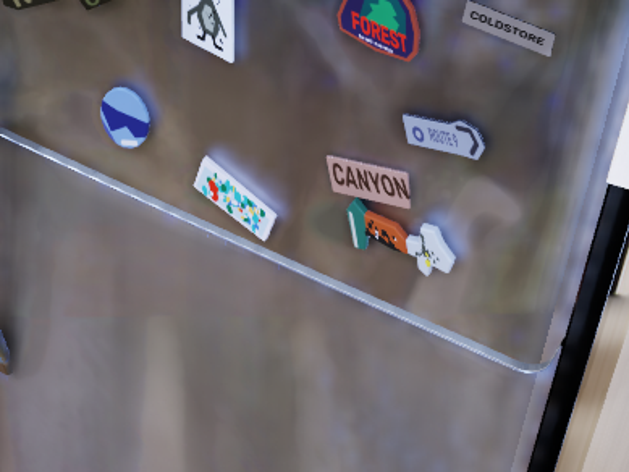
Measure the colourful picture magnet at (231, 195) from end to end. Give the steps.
Real size ≈ 9.2 cm
Opposite edges: (199, 170), (271, 228)
Size in pixels = √((271 - 199)² + (228 - 170)²) = 92 px
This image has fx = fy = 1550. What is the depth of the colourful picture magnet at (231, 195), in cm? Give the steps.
Depth = focal length · real size / size in pixels = 1550 · 9.2 / 92 = 155.0 cm
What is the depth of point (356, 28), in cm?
133.9
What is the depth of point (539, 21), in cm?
125.5
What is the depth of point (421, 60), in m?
1.338
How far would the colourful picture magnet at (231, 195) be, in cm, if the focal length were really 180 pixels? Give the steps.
Depth = focal length · real size / size in pixels = 180 · 9.2 / 92 = 18.0 cm
